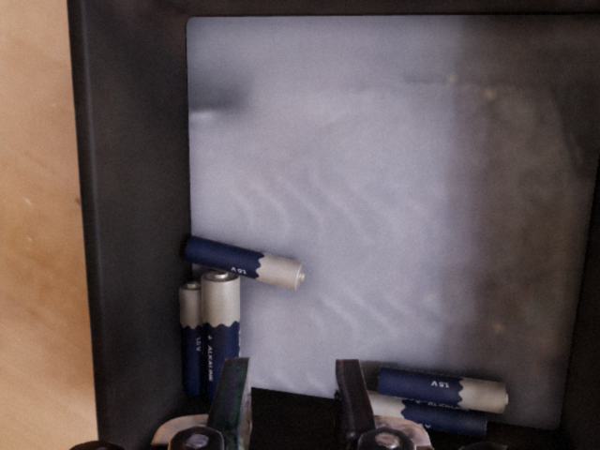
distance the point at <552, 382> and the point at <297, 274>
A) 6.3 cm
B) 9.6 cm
B) 9.6 cm
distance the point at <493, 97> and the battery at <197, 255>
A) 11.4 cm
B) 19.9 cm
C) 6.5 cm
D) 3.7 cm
A) 11.4 cm
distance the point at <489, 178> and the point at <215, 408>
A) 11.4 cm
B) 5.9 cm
A) 11.4 cm
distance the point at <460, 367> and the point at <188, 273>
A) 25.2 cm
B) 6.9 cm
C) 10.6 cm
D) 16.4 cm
C) 10.6 cm
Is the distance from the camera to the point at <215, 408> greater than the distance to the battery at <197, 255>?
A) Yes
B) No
B) No
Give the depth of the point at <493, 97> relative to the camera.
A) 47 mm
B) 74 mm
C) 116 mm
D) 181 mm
D) 181 mm
